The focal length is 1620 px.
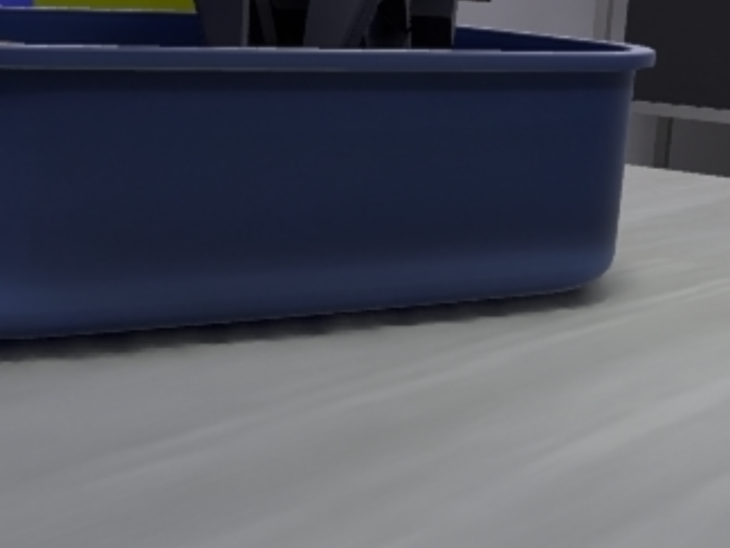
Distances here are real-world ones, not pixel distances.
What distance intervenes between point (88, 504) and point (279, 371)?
9.8 centimetres

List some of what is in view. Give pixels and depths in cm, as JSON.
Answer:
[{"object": "dark blue container", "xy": [272, 171], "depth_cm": 37.9}]

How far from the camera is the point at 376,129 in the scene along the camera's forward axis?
0.393 m

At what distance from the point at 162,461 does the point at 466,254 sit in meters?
0.144

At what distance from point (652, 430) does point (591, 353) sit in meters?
0.063

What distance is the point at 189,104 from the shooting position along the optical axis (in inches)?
14.29

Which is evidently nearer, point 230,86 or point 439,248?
point 230,86

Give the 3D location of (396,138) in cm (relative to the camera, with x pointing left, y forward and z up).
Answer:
(-0.8, 39.7, 3.3)

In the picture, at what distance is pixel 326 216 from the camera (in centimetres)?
39.0

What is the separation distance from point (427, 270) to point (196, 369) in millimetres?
78

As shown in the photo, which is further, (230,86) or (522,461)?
(230,86)

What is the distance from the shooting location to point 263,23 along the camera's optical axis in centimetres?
45.4

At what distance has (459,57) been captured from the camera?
39.7 centimetres

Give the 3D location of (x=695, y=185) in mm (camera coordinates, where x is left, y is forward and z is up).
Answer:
(-143, 712, 38)

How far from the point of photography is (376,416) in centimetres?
33.0

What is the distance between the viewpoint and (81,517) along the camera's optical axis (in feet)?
0.859

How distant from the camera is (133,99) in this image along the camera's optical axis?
355 mm

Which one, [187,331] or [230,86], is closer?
[230,86]
